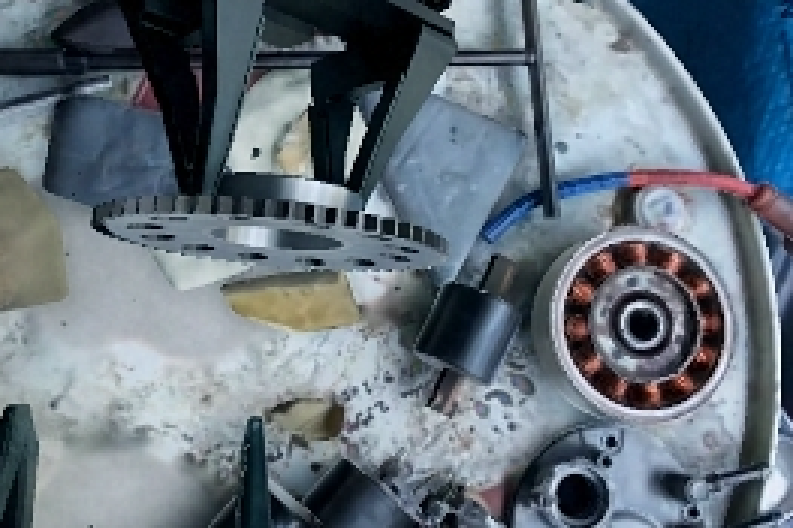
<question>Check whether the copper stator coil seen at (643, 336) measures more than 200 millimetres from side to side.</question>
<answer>no</answer>
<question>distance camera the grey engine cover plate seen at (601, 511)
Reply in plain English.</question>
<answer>The distance between the lens and the grey engine cover plate seen at (601, 511) is 418 millimetres.</answer>
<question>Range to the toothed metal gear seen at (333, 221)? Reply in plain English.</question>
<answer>In this image, the depth of the toothed metal gear seen at (333, 221) is roughly 219 millimetres.</answer>
